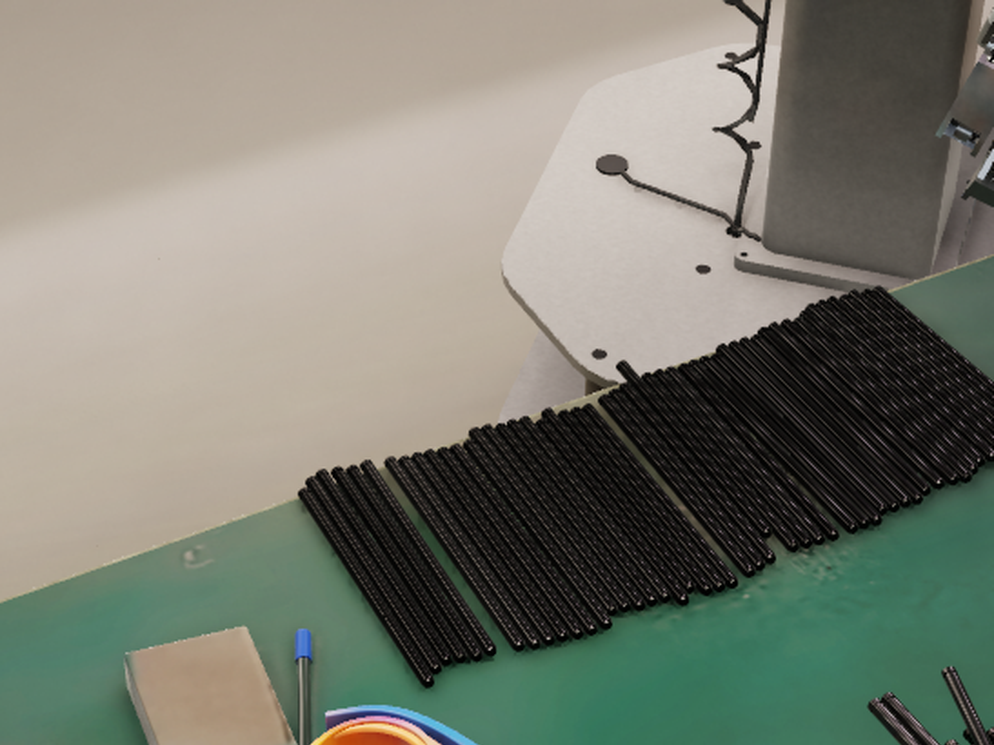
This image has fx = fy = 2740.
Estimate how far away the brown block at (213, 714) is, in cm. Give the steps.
True size ≈ 7.2 cm
Opposite edges: (147, 739), (274, 692)
Apparent size = √((274 - 147)² + (739 - 692)²) = 135 px
Distance from the camera = focal length · true size / apparent size = 2740 · 7.2 / 135 = 146.1 cm
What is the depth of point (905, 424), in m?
1.65
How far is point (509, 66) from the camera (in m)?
3.24
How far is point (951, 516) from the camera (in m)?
1.60
